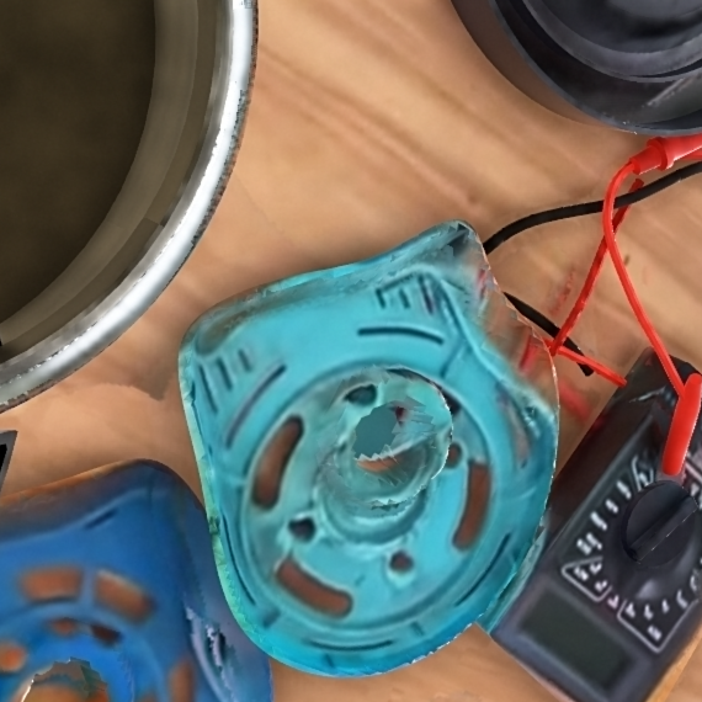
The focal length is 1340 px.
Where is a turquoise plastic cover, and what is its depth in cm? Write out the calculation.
Location: (391, 516)
Edge pixels: (207, 518), (558, 398)
Apparent size = √((558 − 207)² + (518 − 398)²) = 371 px
Real size ≈ 11.7 cm
Depth = focal length × real size ÷ apparent size = 1340 × 11.7 ÷ 371 = 42.3 cm
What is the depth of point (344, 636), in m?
0.419
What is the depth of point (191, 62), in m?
0.267
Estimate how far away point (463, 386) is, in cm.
42.0
